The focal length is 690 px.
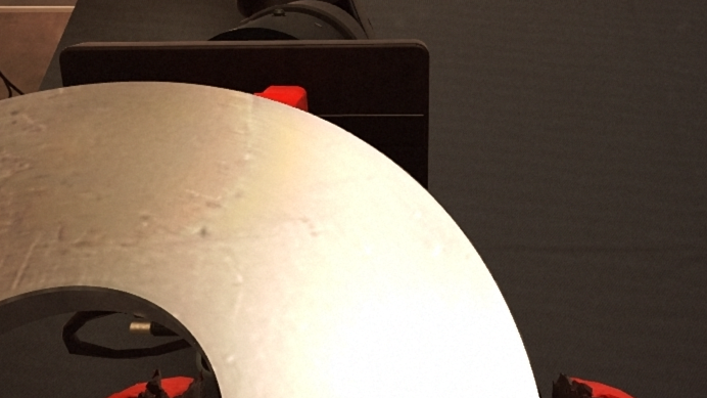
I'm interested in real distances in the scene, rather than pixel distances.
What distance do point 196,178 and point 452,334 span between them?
5.0 centimetres

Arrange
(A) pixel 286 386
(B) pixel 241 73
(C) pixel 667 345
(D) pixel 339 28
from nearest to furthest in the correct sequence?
(A) pixel 286 386
(B) pixel 241 73
(D) pixel 339 28
(C) pixel 667 345

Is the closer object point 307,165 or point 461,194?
point 307,165

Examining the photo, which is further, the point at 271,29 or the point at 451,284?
the point at 271,29

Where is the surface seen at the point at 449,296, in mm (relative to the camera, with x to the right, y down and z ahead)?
(14, 15, 103)

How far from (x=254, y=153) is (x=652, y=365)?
1.018 ft

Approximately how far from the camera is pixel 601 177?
429 mm

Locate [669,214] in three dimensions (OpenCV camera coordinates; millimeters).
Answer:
(194, 10, 410)

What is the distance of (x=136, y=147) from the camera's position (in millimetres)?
123

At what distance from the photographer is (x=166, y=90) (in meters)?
0.130

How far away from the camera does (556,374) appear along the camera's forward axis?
1.175 ft

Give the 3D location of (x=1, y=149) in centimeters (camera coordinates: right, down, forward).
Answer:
(-6.1, -0.9, 12.4)

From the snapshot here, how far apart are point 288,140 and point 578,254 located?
0.315 m

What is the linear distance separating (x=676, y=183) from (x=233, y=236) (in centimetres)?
38.4

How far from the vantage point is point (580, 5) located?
1.717ft

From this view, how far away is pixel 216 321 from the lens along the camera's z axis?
103 mm

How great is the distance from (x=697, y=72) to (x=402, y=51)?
365 mm

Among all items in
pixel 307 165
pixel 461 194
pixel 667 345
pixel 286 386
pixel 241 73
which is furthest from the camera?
pixel 461 194

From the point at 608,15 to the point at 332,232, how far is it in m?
0.475

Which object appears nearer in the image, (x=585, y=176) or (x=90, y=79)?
(x=90, y=79)

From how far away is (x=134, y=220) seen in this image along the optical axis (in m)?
0.114

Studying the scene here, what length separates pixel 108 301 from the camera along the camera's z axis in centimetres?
11.1

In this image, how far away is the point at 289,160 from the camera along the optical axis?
0.119 metres
